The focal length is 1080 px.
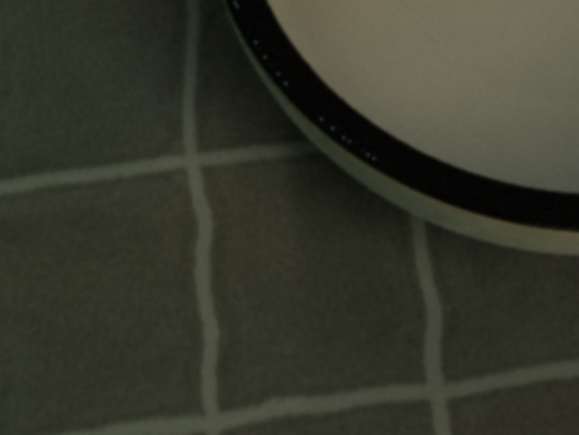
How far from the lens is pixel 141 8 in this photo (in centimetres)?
21.7

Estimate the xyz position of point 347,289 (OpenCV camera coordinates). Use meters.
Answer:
(0.010, 0.013, 0.193)

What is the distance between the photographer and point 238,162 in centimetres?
20.2

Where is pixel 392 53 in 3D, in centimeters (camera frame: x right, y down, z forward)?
(1.8, -2.9, 19.0)

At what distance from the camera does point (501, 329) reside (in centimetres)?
18.7

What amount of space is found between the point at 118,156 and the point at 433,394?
0.236 ft

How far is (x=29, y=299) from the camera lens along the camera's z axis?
19.9cm

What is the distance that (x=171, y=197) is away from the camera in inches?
7.92

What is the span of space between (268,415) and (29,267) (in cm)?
5.1

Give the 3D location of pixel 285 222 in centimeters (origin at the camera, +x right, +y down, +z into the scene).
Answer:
(-0.1, 0.1, 19.8)

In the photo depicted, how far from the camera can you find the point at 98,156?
0.674 feet

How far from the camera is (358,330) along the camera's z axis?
190 mm

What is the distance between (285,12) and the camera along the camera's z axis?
17.3 cm

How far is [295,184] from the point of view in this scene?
199 mm
